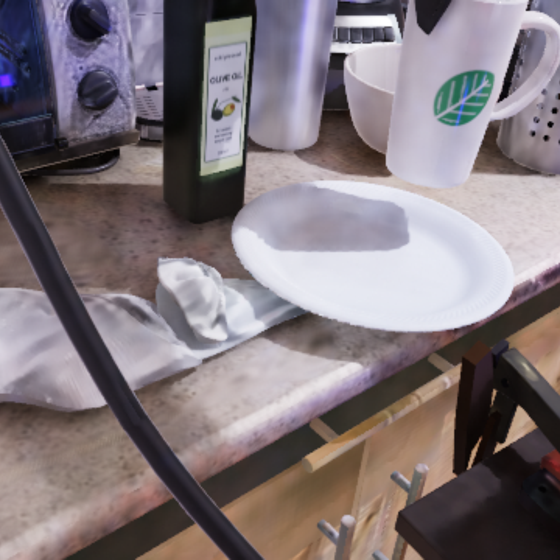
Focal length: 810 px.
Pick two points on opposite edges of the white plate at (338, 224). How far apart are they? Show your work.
Physical size: about 21.7 cm
Opposite edges: (231, 228), (513, 284)
Apparent size = sqrt((513 - 231)^2 + (284 - 228)^2) = 288 px
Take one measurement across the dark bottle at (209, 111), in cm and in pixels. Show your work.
Physical size: about 7.1 cm
Opposite edges: (163, 111), (250, 112)
Apparent size = sqrt((250 - 163)^2 + (112 - 111)^2) = 87 px
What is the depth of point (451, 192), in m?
0.77
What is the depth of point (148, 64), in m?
0.86
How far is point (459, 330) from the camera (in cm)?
61.6
